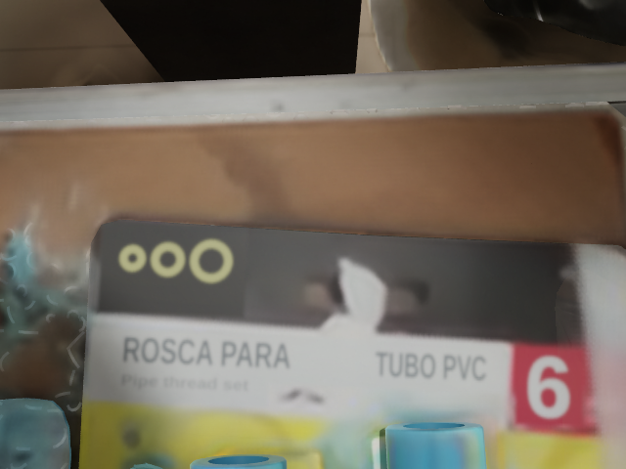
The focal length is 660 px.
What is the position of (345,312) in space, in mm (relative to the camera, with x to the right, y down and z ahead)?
(8, 18, 155)

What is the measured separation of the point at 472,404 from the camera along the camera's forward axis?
0.498 ft

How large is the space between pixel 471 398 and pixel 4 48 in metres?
0.982

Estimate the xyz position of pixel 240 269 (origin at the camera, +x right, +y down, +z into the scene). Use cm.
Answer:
(-1.7, 0.8, 15.6)

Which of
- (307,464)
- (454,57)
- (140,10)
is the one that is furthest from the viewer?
(454,57)

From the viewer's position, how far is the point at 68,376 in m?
0.158

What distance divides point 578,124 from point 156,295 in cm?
11.0

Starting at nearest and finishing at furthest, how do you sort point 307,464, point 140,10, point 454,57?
point 307,464, point 140,10, point 454,57

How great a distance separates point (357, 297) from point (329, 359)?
1.6 centimetres

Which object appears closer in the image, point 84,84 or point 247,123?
point 247,123

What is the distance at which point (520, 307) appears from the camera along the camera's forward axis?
0.503ft

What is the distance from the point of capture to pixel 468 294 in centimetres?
15.4

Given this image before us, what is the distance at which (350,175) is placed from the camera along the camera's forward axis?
0.524 ft

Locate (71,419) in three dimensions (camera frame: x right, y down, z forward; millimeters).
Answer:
(-58, 44, 157)

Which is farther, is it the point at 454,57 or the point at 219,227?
the point at 454,57

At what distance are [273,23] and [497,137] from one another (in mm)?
251

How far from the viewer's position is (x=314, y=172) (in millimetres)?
160

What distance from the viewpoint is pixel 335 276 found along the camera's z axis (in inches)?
6.12

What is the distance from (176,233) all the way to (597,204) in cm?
10.1

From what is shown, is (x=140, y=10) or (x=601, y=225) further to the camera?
(x=140, y=10)

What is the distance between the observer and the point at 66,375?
0.158 meters

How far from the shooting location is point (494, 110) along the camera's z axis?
0.160 meters
